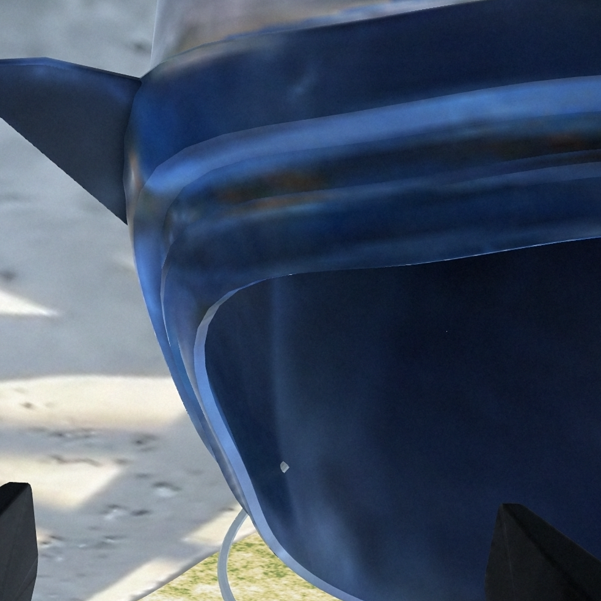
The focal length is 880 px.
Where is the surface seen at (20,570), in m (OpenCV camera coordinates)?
(-0.034, 0.033, 0.107)

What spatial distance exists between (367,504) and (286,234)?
0.495ft

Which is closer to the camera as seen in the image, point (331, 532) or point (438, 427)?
point (331, 532)

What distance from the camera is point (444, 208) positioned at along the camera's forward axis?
0.134 m

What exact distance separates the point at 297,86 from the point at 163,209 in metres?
0.035

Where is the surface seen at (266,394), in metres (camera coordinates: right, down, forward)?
(-0.010, 0.028, 0.262)

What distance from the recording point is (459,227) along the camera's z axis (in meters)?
0.133

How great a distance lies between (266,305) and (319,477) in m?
0.059

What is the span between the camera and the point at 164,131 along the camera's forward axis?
15.2 centimetres

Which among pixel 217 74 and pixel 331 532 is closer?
pixel 217 74

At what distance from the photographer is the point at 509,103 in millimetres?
133

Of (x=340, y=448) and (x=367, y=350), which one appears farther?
(x=367, y=350)

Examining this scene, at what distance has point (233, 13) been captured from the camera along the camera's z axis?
0.163 m

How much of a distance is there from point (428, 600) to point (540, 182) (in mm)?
174

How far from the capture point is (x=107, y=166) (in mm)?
166

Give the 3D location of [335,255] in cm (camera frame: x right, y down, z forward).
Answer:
(0.6, -0.7, 13.9)

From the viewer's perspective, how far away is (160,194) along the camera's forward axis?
6.20 inches

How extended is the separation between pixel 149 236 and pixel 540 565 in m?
0.099

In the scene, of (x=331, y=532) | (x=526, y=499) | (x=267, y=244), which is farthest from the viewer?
(x=526, y=499)

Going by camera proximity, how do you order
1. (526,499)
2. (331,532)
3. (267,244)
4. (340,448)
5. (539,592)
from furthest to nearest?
(526,499) → (340,448) → (331,532) → (267,244) → (539,592)

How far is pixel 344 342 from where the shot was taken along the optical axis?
0.309 m

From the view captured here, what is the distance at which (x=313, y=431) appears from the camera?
27.3 centimetres
